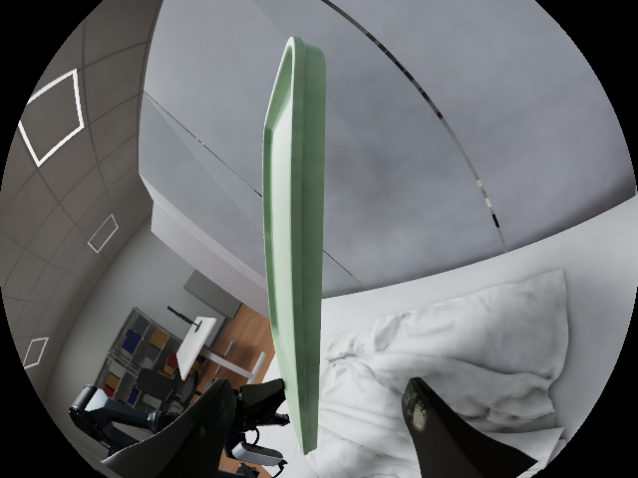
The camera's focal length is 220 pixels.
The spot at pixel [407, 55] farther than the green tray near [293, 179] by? about 113 mm
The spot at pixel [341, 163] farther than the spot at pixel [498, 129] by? about 148 mm
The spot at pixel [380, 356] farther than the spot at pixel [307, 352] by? about 295 mm
